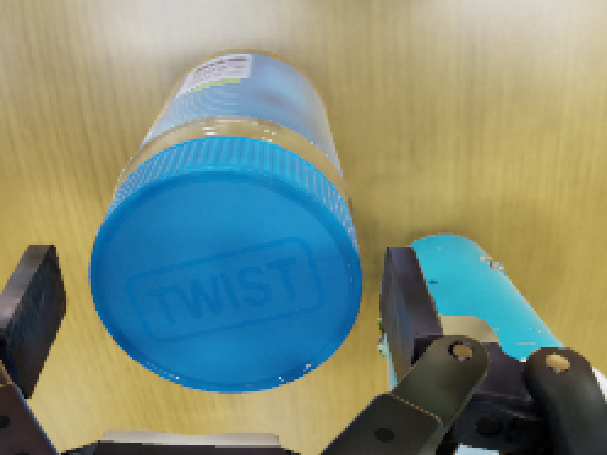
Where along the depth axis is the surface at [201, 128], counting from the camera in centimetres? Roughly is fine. 16 centimetres
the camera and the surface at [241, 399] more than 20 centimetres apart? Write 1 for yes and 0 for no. 1
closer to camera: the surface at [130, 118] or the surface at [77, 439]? The surface at [130, 118]
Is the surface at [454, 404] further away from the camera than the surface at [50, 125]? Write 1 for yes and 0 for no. 0
